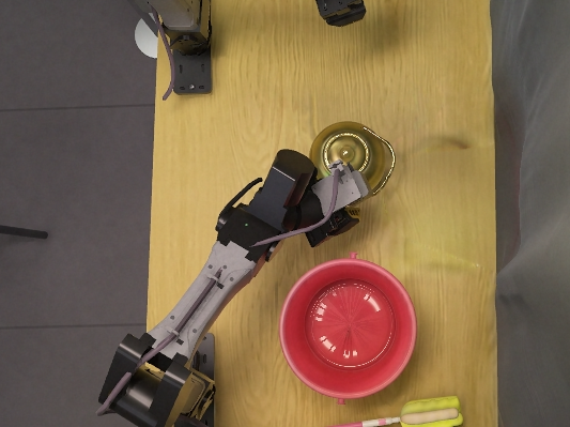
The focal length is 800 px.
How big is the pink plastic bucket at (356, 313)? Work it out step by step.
Physical size ≈ 21.0 cm
Opposite edges: (298, 378), (397, 279)
Size in the image = sqrt((397 - 298)^2 + (378 - 279)^2) = 140 px
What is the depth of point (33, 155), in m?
2.22
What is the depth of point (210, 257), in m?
1.04
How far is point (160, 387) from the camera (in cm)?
94.9
